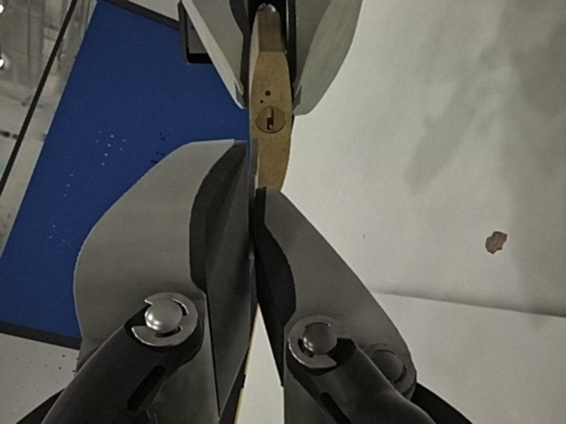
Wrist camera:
* **the brass lock located at [270, 68] minus the spot at [99, 267] depth:** 2.7 in.
* **nearest to cam (the spot at [289, 100]|the spot at [412, 317]):** The spot at [289, 100].
* **the spot at [304, 390] distance from lens:** 3.4 in.
* **spatial distance the spot at [378, 344] to the brass lock located at [270, 68]:** 3.4 in.
* **real distance the spot at [187, 364] to the spot at [289, 100]:** 3.7 in.
* **the spot at [378, 344] or the spot at [311, 220] in front:** The spot at [378, 344].
* **the spot at [187, 364] depth from viewpoint:** 3.2 in.
